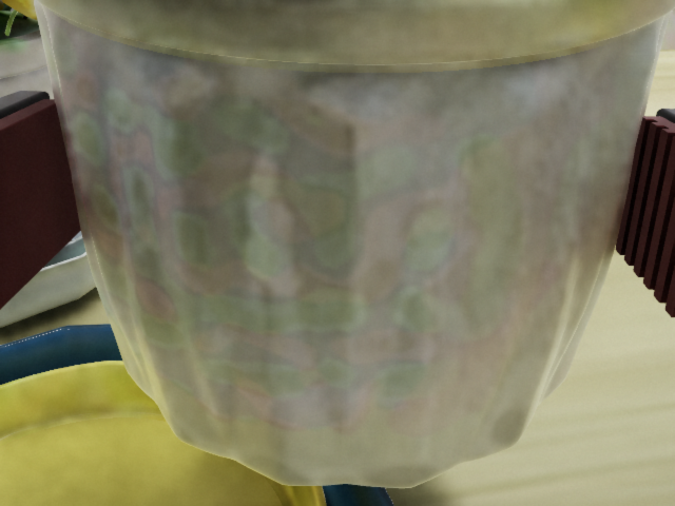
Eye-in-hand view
Find the depth of the point at (x=526, y=305). Answer in a sentence.

Its depth is about 9.1 centimetres.

In this image, which is closer: the point at (x=322, y=378) or the point at (x=591, y=468)? Answer in a sentence.

The point at (x=322, y=378) is closer.

Report the depth value at the point at (x=394, y=233). Tell me briefly.

7.8 centimetres or so.

Depth reading at the point at (x=476, y=30)? Tell me briefly.

About 6.5 centimetres from the camera.

Pick the farther one: the point at (x=532, y=433) or the point at (x=402, y=69). Answer in a sentence.

I'd go with the point at (x=532, y=433).

How far is the point at (x=402, y=69) away from the point at (x=476, y=30)? Tell me briefly.

~0.8 centimetres

How far is the point at (x=526, y=305) from the point at (x=322, y=378)? Answer in a sentence.

It's about 2.8 centimetres.

